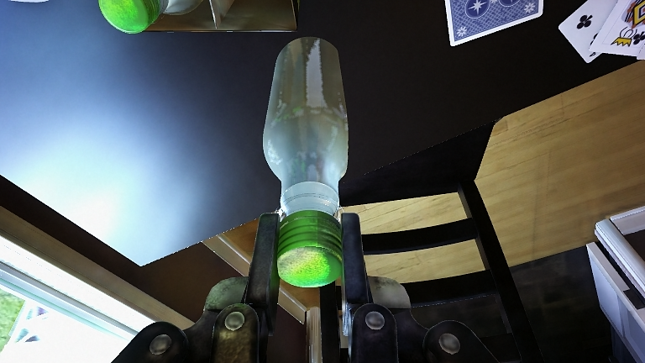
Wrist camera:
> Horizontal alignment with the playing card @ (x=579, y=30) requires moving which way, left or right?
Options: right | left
right
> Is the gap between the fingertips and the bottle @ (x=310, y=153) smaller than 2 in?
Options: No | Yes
Yes
